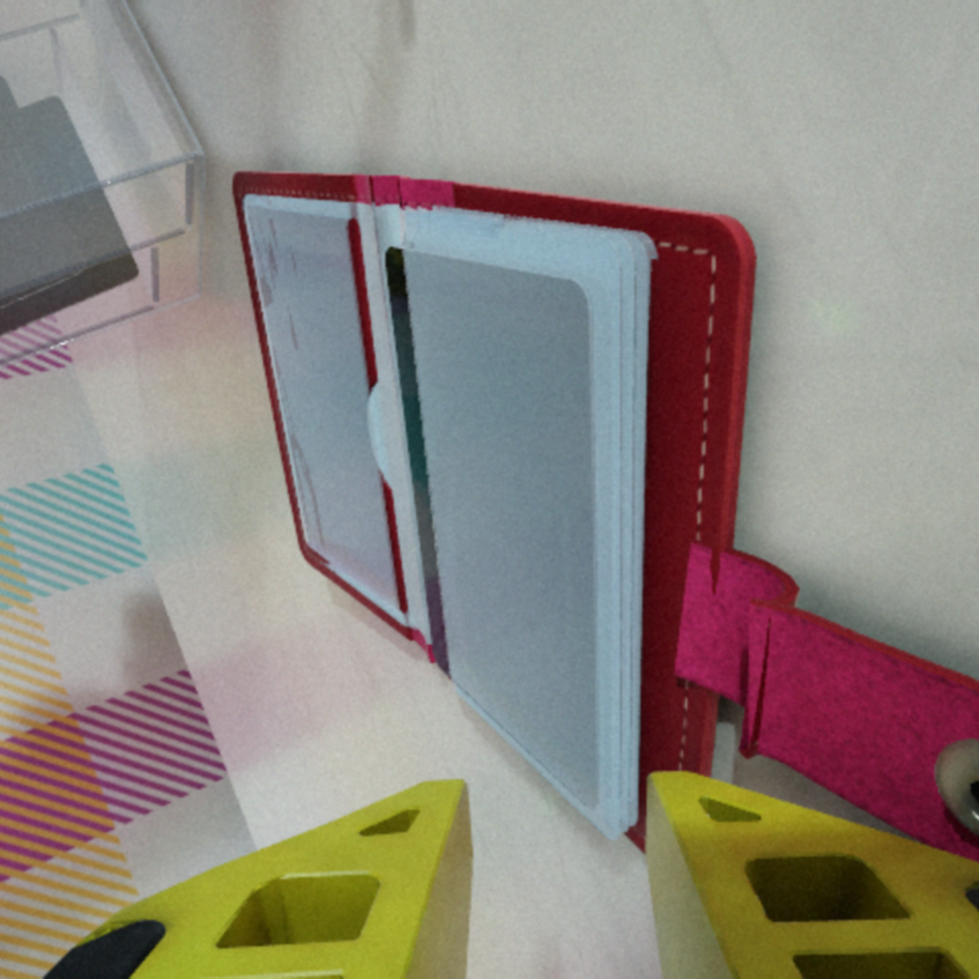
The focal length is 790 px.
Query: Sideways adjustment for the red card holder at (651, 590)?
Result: right 1.3cm
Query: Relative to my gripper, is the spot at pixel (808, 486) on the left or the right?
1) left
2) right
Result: 2
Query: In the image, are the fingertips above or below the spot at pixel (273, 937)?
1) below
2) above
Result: 2
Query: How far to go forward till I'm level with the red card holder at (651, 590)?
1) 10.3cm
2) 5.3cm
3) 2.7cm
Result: 3
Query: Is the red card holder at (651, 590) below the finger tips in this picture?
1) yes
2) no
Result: 2
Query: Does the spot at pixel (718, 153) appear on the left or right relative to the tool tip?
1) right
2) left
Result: 1
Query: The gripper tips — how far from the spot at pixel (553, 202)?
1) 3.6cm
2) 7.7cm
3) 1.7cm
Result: 2
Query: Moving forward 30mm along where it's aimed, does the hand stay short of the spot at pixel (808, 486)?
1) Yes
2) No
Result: 2
